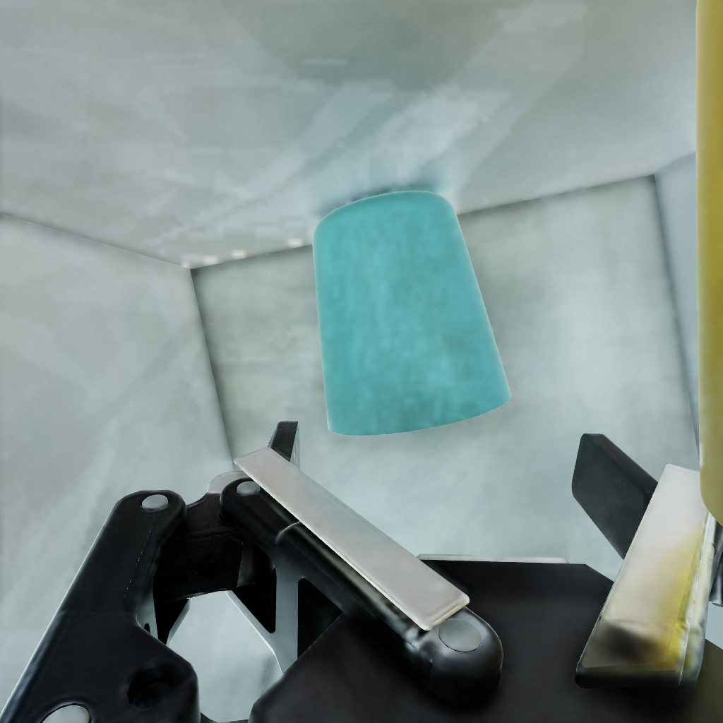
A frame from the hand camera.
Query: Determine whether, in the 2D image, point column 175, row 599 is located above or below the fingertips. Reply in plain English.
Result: Point column 175, row 599 appears below the fingertips in the 2D image.
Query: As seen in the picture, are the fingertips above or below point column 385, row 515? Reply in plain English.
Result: The fingertips appear above point column 385, row 515 in the picture.
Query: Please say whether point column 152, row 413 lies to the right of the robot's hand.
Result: No
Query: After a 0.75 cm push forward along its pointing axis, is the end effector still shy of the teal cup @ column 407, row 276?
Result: Yes
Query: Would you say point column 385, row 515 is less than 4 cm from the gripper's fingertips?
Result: No
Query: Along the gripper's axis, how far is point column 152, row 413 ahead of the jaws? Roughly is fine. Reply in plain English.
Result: Estimated 2 cm.
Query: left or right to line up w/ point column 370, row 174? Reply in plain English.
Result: Going by the photo, left.
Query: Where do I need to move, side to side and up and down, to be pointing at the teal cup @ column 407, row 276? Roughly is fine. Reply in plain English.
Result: Jog 1 cm to the left and 5 cm up.
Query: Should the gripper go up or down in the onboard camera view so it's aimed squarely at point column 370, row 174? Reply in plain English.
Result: Nudge it up.
